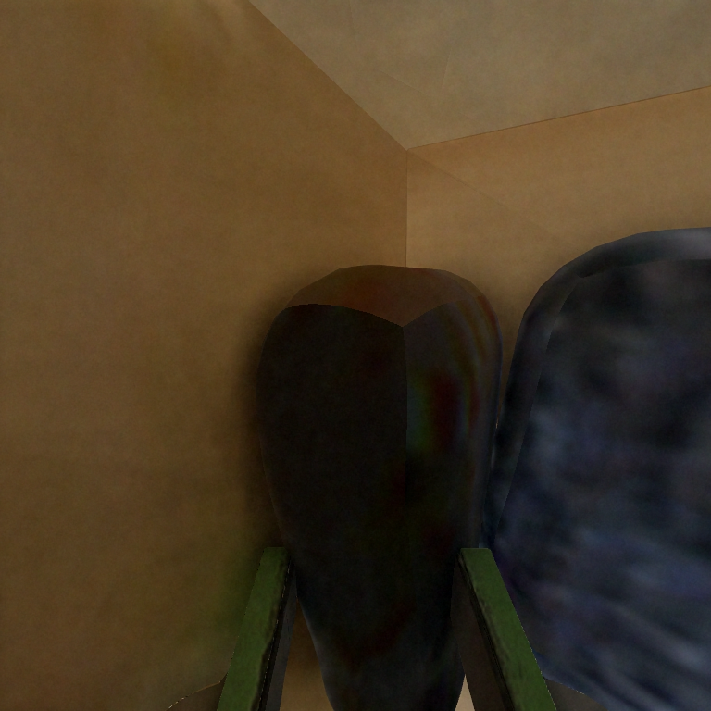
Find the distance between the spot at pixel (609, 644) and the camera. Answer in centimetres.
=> 9.7 cm.
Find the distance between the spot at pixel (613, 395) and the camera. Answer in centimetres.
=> 7.8 cm.
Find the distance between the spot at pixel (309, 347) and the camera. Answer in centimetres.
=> 6.1 cm.
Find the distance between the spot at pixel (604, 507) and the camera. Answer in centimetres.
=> 8.5 cm.
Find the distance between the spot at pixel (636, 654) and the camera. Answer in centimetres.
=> 9.3 cm.
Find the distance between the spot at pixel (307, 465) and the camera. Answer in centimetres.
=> 6.1 cm.
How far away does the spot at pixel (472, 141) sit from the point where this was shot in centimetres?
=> 13.8 cm.
